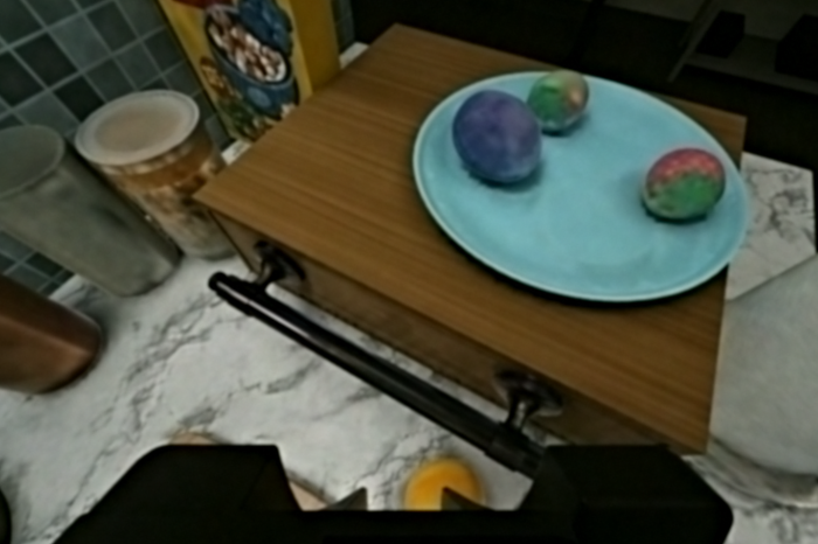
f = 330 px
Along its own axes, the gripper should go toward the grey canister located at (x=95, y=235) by 27.5 centimeters to the left and 8.4 centimeters up.
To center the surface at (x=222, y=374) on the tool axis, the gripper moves 17.9 centimeters to the left and 5.1 centimeters down.
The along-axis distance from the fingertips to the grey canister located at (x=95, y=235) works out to 19.1 centimeters.
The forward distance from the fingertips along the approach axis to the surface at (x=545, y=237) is 14.1 centimeters.
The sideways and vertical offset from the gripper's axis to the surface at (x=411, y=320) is 0.6 centimeters to the right and 3.1 centimeters up.
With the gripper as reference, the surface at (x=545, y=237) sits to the right.
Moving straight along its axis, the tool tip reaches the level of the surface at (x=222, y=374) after 17.6 centimeters.
